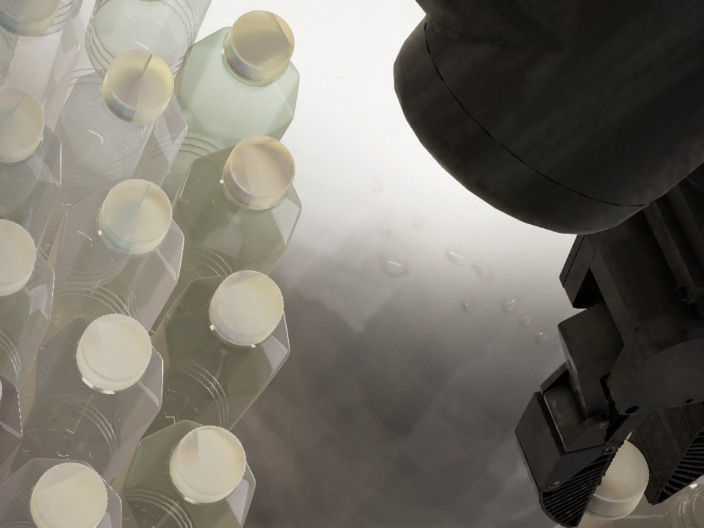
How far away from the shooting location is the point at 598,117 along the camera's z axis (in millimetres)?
499

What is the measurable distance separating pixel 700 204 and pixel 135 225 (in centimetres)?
30.2

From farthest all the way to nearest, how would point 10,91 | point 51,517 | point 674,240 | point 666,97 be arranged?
point 10,91 > point 51,517 > point 674,240 > point 666,97

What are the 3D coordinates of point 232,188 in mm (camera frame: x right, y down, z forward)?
(-52, -32, 889)

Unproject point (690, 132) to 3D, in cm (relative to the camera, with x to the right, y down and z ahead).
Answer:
(8.2, -3.2, 50.3)

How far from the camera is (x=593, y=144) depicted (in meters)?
0.503

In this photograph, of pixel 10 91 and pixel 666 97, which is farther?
pixel 10 91

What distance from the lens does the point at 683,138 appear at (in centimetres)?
50.4

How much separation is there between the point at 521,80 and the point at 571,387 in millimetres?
242

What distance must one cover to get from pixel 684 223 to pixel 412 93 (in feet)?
0.487

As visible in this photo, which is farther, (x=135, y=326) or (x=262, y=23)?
(x=262, y=23)

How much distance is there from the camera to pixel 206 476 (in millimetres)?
838

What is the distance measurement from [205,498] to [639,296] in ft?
0.844

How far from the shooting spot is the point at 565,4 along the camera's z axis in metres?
0.491

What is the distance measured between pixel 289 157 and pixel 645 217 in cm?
25.9

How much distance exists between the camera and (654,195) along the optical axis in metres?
0.526

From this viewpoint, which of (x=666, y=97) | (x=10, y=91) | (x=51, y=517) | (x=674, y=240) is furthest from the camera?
(x=10, y=91)

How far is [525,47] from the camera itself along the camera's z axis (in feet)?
1.642

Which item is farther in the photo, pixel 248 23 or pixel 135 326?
pixel 248 23

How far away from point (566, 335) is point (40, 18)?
0.314 meters

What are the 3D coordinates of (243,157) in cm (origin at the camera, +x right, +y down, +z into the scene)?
(-4.6, -4.6, 88.6)

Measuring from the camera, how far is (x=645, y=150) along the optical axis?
50.5 centimetres

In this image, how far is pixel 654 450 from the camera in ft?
2.573
